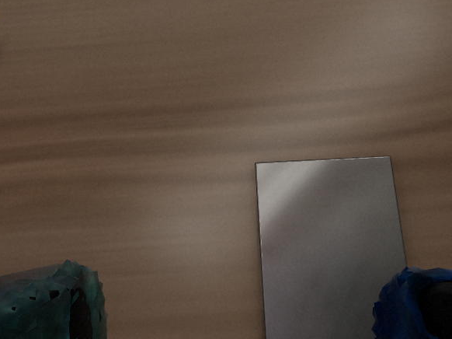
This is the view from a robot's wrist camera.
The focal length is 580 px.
Would you say point (318, 124) is less than 2 inches from the gripper's fingertips?
A. Yes
B. No
-> B
